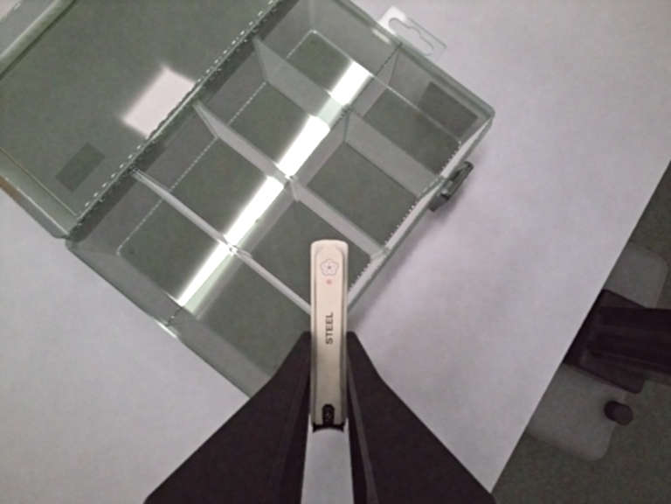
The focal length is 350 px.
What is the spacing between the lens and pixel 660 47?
24.0 centimetres

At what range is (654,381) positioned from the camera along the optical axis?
58.4cm

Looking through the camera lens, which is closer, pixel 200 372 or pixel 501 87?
pixel 200 372

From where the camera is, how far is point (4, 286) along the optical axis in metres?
0.205

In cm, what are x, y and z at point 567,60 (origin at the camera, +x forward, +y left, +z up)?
(23.6, -15.8, 13.0)

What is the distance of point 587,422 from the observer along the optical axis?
702 millimetres

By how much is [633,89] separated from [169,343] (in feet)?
1.130

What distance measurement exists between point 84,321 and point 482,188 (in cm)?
25.7

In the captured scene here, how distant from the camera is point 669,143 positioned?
232 mm

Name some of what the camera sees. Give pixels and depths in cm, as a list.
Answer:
- cream nail clipper [324, 292]: 12.9 cm

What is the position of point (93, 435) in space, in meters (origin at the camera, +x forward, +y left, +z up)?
(0.198, 0.139, -0.105)

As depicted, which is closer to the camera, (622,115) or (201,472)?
(201,472)

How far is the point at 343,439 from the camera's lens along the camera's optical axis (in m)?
0.204

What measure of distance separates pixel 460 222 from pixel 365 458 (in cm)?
17.8

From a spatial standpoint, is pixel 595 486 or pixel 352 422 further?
pixel 595 486

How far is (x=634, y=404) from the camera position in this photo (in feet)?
2.969

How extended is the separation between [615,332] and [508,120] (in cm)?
55.4

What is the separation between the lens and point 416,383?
0.209 m
